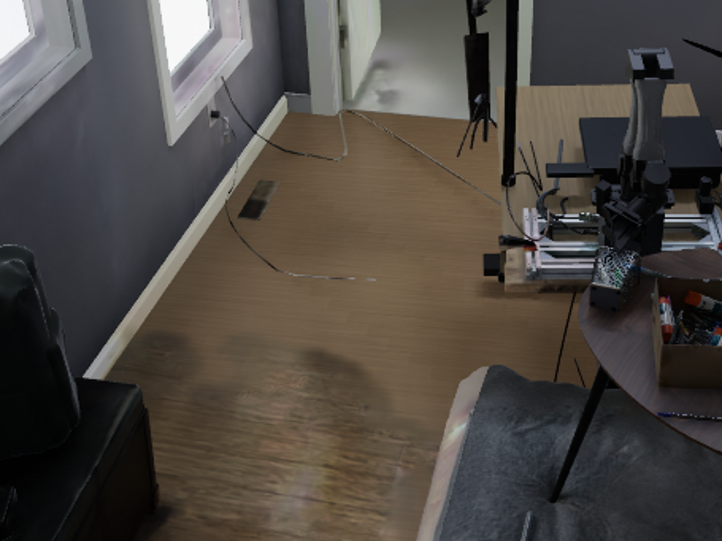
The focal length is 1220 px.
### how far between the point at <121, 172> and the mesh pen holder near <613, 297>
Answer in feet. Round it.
6 ft.

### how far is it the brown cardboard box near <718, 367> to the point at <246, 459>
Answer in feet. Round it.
6 ft.

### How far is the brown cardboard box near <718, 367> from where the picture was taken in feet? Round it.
8 ft.

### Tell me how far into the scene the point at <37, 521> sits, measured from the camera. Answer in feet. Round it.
9 ft.

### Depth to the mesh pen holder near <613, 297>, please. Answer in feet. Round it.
8 ft.

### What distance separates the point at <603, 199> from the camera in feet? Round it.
9 ft.

